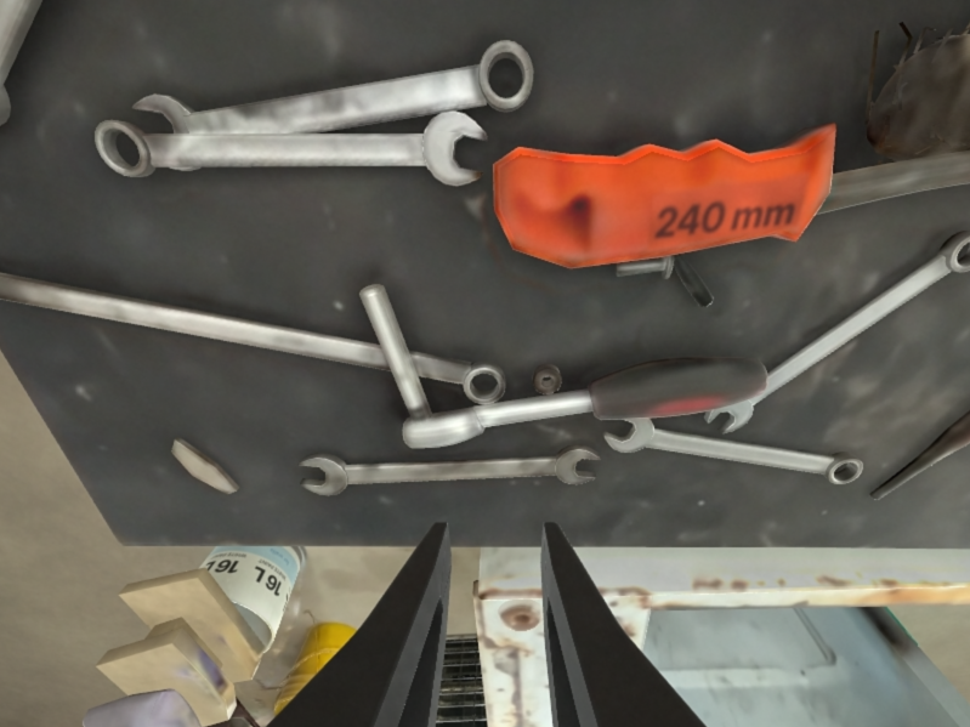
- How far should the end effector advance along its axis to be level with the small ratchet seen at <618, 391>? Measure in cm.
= 6.7
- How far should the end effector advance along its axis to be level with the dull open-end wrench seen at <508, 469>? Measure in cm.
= 7.9
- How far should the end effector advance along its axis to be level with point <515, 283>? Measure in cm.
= 8.8
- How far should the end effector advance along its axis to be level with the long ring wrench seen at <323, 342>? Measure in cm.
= 8.0
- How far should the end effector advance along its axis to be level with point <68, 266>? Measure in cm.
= 8.7
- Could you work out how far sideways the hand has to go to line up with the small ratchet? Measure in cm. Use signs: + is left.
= -4.5
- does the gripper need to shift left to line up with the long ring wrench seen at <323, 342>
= Yes
